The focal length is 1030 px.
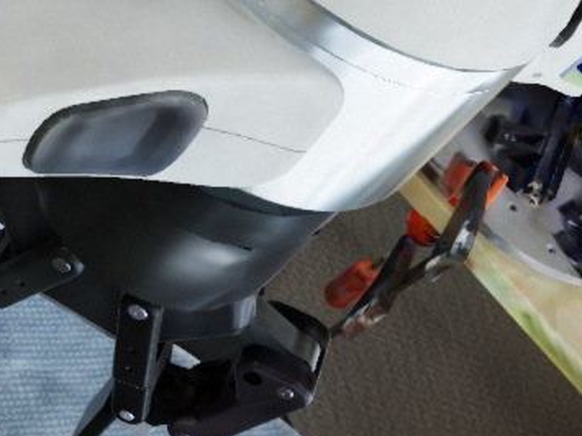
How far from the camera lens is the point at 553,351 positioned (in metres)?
0.758

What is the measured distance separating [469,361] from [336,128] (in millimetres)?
1652

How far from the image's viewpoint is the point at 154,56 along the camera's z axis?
0.566ft

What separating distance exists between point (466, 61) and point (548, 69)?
0.599m

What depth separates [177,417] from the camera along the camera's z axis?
0.322m

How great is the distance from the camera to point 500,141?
0.763 meters

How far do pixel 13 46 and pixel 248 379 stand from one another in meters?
0.156

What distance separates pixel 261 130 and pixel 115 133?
2.7cm

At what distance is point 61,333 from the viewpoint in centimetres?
66.1

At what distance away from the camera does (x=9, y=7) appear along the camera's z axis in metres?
0.169

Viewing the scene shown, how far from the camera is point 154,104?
0.569 ft

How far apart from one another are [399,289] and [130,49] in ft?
1.840

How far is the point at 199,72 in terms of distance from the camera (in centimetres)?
17.4

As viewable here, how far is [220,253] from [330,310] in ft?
4.869

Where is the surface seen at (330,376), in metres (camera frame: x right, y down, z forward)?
(0.062, 0.253, 1.656)

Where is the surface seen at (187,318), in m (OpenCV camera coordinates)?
(-0.029, 0.029, 0.290)

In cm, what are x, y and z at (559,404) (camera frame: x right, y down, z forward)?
(46.4, 32.5, 185.1)

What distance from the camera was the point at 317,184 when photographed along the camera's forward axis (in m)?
0.208
